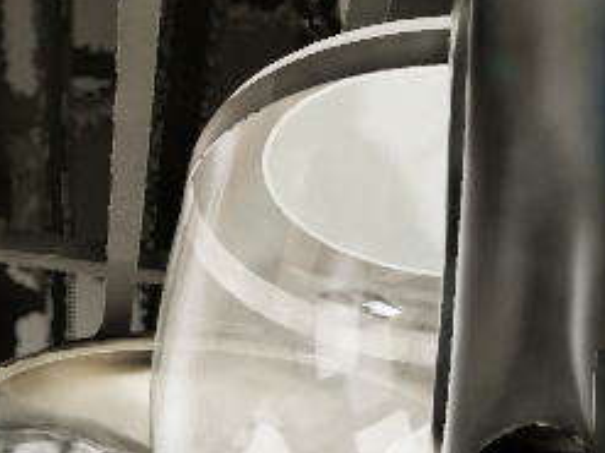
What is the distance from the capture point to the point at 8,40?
427mm

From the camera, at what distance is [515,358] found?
0.765ft

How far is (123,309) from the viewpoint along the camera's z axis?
0.500m

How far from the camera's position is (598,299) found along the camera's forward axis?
0.767ft

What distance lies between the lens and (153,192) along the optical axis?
516 millimetres

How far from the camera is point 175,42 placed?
44.6 cm

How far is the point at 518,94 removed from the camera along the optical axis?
242mm

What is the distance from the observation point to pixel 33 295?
56.3cm

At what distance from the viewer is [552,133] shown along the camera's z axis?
0.779 feet
